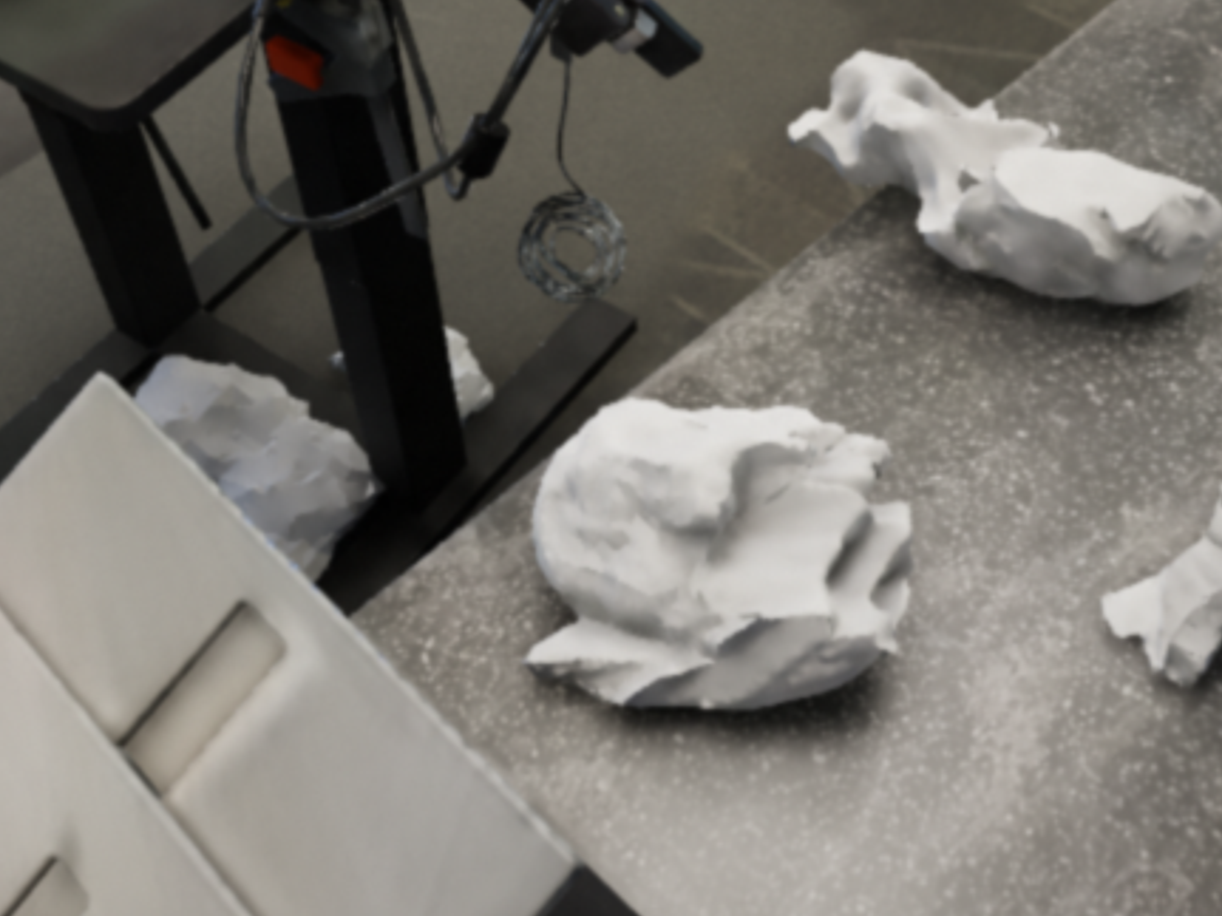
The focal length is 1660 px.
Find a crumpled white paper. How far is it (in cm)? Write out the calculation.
Position in the image: (996, 205)
Edge pixels: (810, 110), (1199, 279)
Apparent size = √((1199 - 810)² + (279 - 110)²) = 424 px
Real size ≈ 18.9 cm
Depth = focal length · real size / apparent size = 1660 · 18.9 / 424 = 74.0 cm
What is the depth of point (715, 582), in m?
0.61
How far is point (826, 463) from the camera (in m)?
0.63
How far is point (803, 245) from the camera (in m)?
1.94
